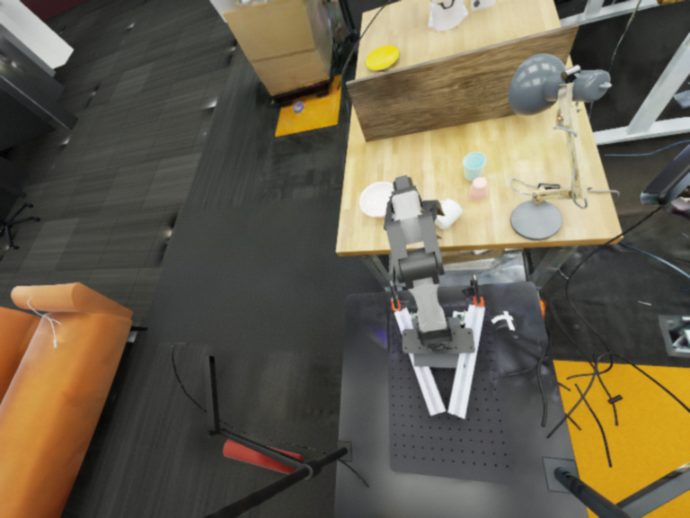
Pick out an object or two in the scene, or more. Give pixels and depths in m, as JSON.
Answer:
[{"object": "desk lamp", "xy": [551, 83], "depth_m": 0.660}, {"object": "dark wooden board", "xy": [467, 89], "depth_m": 1.070}, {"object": "mint green cup", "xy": [475, 160], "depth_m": 1.079}]

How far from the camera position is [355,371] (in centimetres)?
96.5

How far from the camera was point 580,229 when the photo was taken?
92.4 centimetres

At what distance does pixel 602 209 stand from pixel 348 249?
2.716ft

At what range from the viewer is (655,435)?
1.21m

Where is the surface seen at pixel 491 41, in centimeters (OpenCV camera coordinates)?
(65.7, -97.0, 133.6)

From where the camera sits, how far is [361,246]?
3.750 ft

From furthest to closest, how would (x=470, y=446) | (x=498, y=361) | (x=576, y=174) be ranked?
(x=498, y=361)
(x=470, y=446)
(x=576, y=174)

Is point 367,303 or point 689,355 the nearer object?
point 367,303

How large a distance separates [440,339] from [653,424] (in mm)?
1178

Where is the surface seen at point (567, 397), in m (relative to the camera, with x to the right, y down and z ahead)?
(0.995, 0.621, 1.337)

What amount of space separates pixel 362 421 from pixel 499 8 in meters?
1.86

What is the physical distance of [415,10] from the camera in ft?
5.22

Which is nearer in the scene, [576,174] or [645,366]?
[576,174]

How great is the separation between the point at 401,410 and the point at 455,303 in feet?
1.19

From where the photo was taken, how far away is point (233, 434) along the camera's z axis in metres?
0.73

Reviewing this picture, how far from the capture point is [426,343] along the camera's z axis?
80.5 centimetres

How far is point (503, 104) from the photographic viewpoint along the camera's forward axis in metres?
1.11
